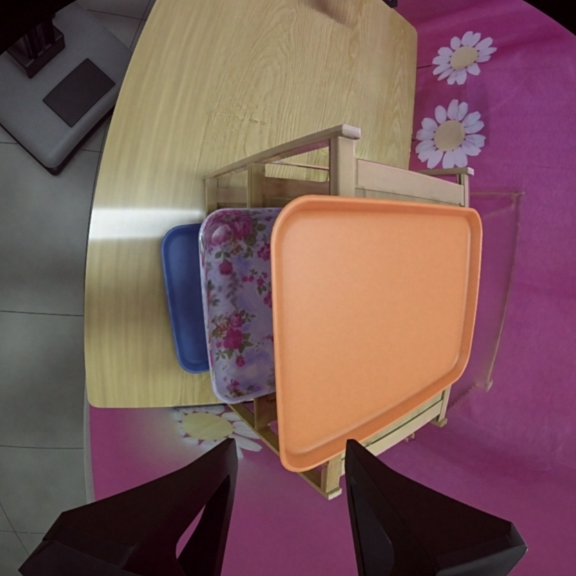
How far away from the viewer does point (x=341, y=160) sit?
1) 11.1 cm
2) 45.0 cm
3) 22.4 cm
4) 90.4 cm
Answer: 3
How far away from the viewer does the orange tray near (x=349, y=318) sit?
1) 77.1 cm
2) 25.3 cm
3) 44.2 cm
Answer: 2
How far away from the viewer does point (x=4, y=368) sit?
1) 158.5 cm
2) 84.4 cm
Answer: 2
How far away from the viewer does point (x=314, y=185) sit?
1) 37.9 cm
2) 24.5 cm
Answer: 1
